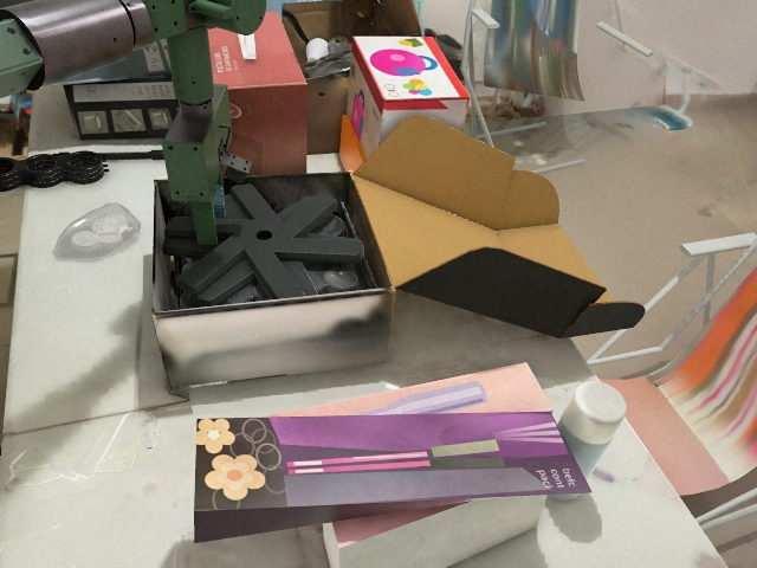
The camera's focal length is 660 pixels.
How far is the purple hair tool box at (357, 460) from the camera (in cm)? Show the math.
Actual span ~ 34.1 cm
Edges: (195, 481), (562, 434)
Apparent span = sqrt((562 - 195)**2 + (481 - 434)**2) = 370 px
Distance from the camera = focal length * actual span / apparent span = 660 * 34.1 / 370 = 60.8 cm
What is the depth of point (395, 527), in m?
0.58
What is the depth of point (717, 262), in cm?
225.2
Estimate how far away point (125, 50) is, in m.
0.55
